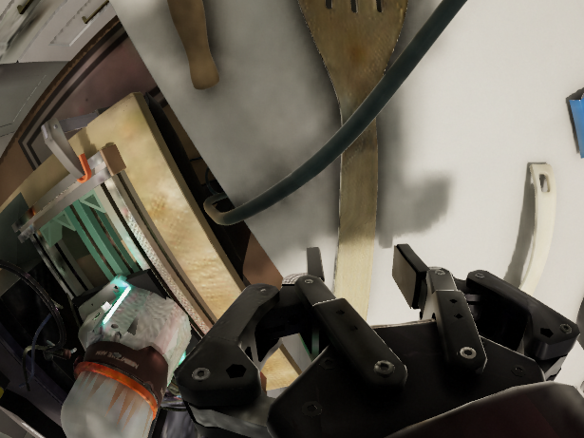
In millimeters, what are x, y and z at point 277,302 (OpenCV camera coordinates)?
(-6, 33, 112)

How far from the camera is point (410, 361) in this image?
73mm

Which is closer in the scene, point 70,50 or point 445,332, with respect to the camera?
point 445,332

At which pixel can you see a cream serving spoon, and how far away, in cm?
[547,214], 15.6 cm

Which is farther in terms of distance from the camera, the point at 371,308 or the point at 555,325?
the point at 371,308

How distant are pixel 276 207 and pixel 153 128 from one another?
0.274 meters

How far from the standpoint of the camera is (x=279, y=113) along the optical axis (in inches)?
6.07

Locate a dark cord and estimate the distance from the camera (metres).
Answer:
(363, 121), 0.116 metres

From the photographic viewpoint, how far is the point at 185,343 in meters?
0.415

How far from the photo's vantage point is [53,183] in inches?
14.46

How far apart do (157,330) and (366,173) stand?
346 millimetres

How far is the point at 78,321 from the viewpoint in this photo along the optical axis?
16.32 inches

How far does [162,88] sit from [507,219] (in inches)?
9.75

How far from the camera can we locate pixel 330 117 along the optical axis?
155mm

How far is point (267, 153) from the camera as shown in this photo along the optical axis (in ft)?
0.538

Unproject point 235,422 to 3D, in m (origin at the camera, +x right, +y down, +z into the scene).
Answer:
(-0.016, 0.054, 0.065)

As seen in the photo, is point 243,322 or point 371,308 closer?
point 243,322

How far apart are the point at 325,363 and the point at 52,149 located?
37.7 centimetres

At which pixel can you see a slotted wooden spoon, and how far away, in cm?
(364, 34), 12.8 cm

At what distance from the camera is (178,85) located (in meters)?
0.147
